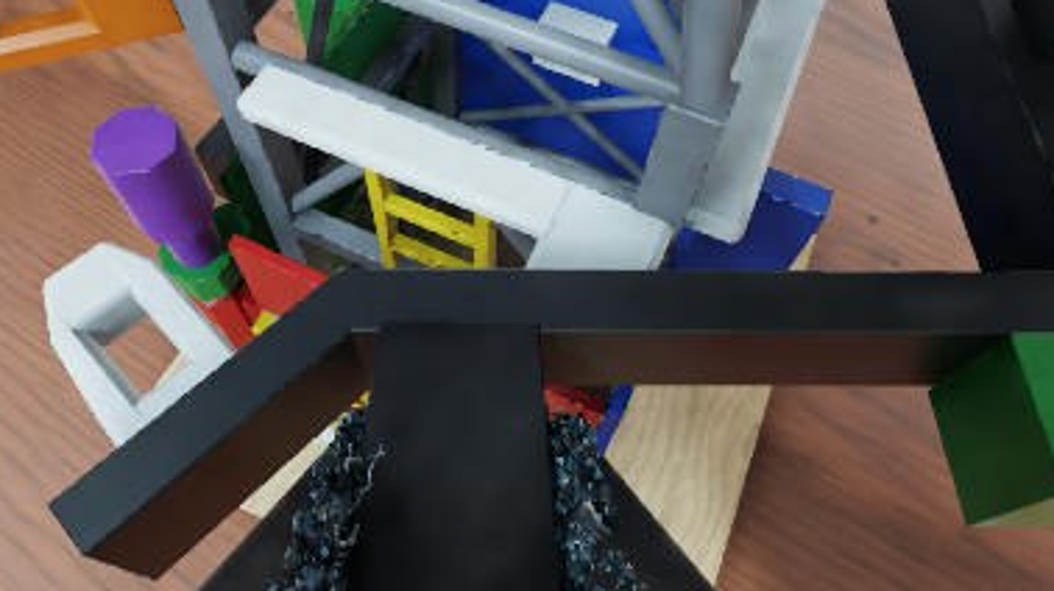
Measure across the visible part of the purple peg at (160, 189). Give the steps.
Physical size ≈ 1.6 cm
Edge pixels: (128, 211), (199, 164)
Size in pixels = √((199 − 128)² + (211 − 164)²) = 85 px
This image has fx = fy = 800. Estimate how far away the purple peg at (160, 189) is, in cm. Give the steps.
Depth = focal length × physical size ÷ size in pixels = 800 × 1.6 ÷ 85 = 15.1 cm
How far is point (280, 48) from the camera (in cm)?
37.3
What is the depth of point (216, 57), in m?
0.14
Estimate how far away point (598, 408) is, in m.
0.15
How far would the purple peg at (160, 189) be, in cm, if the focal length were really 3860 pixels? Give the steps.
Depth = focal length × physical size ÷ size in pixels = 3860 × 1.6 ÷ 85 = 72.7 cm
